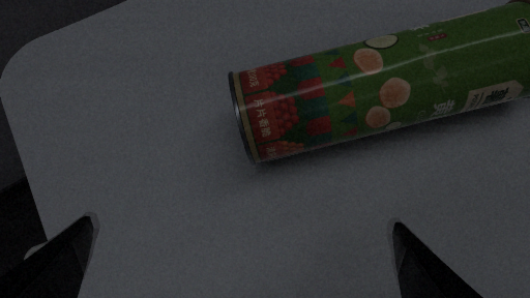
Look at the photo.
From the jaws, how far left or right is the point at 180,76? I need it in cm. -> Left by 7.2 centimeters
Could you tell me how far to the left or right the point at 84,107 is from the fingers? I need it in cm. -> Left by 15.7 centimeters
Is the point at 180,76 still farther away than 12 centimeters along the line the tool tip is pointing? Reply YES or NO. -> YES
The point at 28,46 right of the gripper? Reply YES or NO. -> NO
